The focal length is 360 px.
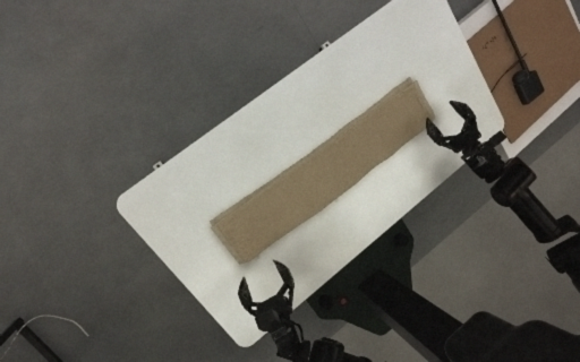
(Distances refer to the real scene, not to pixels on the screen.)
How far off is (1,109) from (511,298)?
3076 millimetres

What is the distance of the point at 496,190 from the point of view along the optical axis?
1090 mm

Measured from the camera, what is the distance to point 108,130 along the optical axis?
5.389ft

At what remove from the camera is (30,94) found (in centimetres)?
154.3

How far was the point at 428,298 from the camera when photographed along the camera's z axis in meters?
2.250

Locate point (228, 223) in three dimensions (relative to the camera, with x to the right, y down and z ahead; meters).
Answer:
(-0.178, 0.122, 1.038)

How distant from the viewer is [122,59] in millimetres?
1628

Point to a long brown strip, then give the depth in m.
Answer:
(240, 232), 1.054 m

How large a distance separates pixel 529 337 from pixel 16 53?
2.051 m

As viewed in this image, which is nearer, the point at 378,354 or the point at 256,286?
the point at 256,286

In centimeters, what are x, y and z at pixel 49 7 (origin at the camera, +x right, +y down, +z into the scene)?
(-102.2, -73.8, 152.9)

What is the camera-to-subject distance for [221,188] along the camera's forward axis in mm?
1032

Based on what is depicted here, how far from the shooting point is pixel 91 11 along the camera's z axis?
5.163ft

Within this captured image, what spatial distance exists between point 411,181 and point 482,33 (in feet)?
4.410

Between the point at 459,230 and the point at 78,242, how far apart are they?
2.123 meters

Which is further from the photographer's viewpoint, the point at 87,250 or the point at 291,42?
the point at 291,42

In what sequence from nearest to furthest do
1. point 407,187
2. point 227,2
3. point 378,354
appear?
1. point 407,187
2. point 227,2
3. point 378,354

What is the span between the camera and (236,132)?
1025mm
